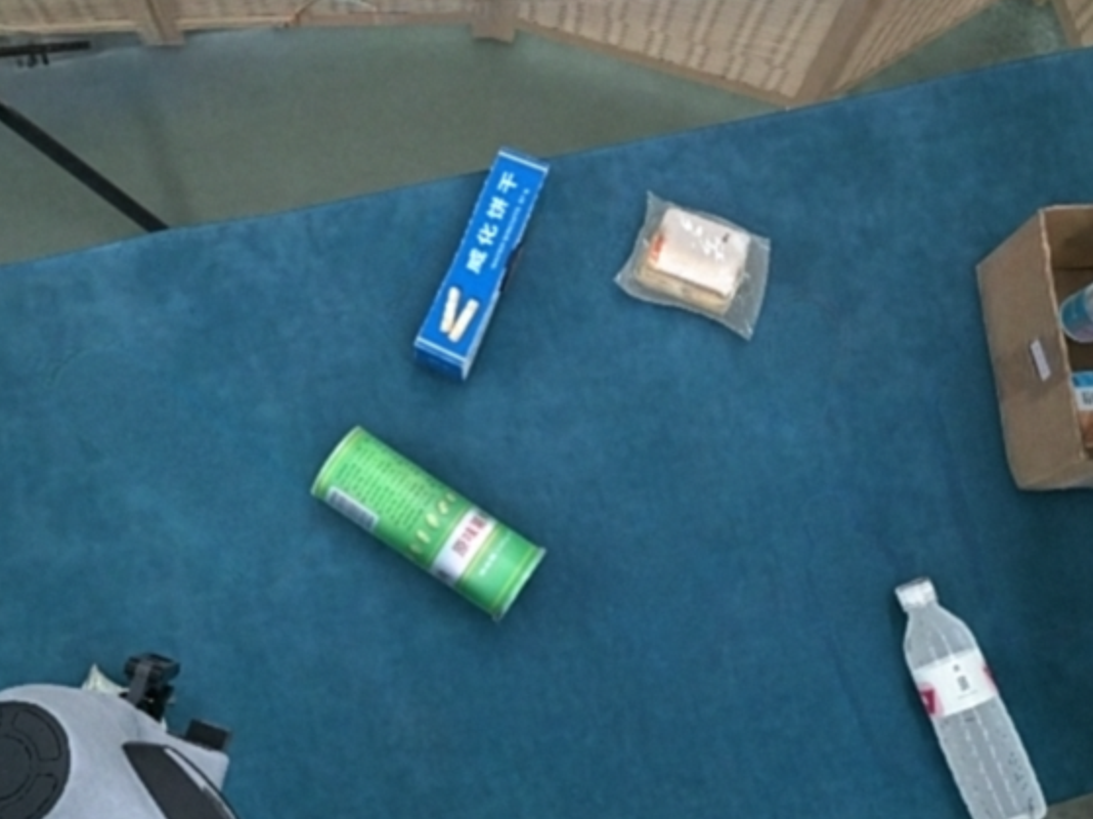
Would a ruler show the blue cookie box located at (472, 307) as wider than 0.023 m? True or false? True.
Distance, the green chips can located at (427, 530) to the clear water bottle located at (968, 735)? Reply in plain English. About 0.5 m, straight-line.
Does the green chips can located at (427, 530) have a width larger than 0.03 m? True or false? True.
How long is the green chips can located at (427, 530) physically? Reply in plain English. Roughly 0.2 m at its longest.
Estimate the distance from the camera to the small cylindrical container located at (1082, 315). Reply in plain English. Somewhere near 1.3 m.
